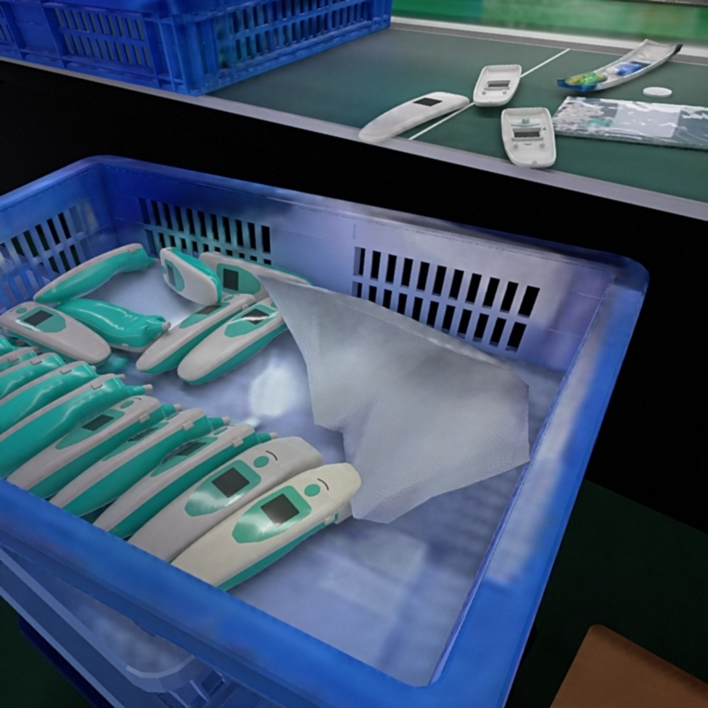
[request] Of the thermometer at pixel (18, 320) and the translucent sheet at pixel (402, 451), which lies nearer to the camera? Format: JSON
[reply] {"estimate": "translucent sheet"}
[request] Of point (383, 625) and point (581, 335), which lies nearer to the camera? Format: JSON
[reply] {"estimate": "point (383, 625)"}
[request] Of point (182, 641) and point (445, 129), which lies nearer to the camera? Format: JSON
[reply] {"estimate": "point (182, 641)"}
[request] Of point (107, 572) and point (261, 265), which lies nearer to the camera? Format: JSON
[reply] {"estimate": "point (107, 572)"}
